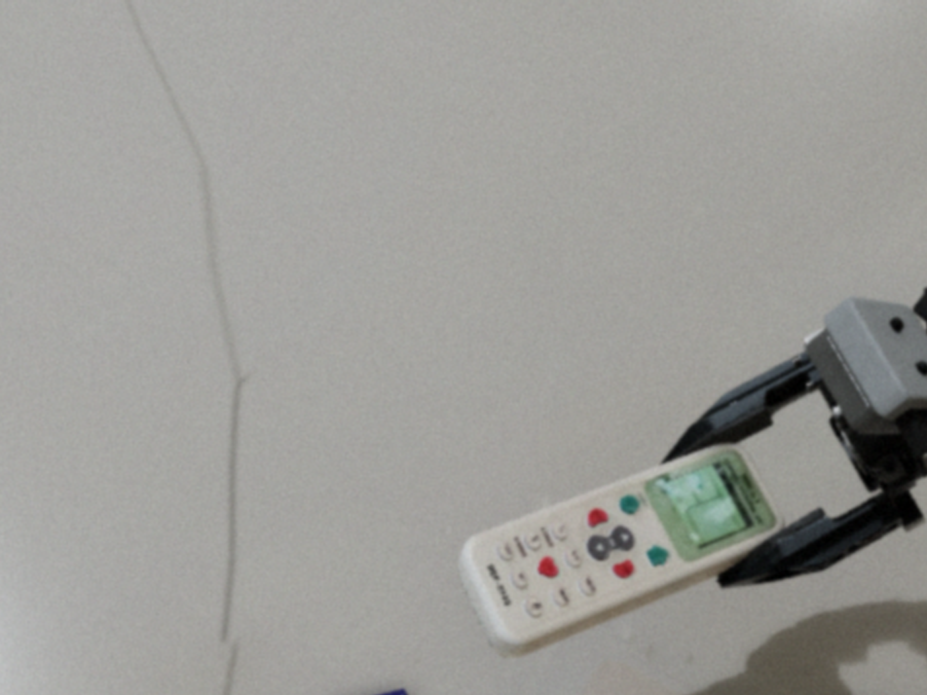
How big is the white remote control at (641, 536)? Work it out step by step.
True span ≈ 13.3 cm
Endpoints: (473, 606), (767, 485)
Span in the image = √((767 - 473)² + (606 - 485)²) = 318 px
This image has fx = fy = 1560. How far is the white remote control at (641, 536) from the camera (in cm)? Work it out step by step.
Depth = focal length · true span / span in the image = 1560 · 13.3 / 318 = 65.2 cm
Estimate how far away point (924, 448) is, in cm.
56.5
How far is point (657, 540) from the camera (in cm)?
62.6
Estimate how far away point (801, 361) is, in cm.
65.4
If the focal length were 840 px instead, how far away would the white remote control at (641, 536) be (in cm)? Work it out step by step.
Depth = focal length · true span / span in the image = 840 · 13.3 / 318 = 35.1 cm
